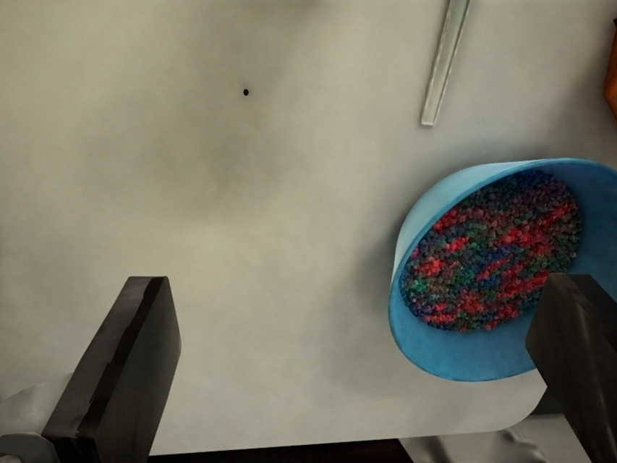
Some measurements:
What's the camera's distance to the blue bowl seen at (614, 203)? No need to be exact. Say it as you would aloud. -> twenty-nine centimetres
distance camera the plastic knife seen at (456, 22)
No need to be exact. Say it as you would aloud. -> twenty-seven centimetres
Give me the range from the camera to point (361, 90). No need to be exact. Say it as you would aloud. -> twenty-eight centimetres
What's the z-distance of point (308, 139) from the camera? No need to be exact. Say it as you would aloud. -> twenty-nine centimetres
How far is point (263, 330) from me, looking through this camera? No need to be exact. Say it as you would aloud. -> thirty-six centimetres
